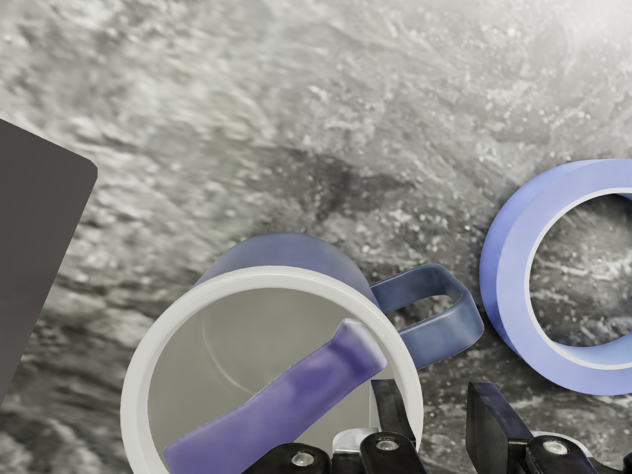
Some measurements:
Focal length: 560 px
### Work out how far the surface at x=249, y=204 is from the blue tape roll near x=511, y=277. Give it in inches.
I get 4.8 inches.

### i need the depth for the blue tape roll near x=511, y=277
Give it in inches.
Its depth is about 9.5 inches.

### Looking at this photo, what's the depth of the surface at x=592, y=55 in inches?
10.0 inches, roughly.

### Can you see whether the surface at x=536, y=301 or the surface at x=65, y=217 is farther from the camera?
The surface at x=65, y=217 is the farther one.

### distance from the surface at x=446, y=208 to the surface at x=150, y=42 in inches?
Straight line: 6.1 inches.

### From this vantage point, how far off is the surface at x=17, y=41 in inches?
Roughly 9.8 inches.

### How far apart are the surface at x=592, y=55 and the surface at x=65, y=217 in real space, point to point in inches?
I get 33.0 inches.

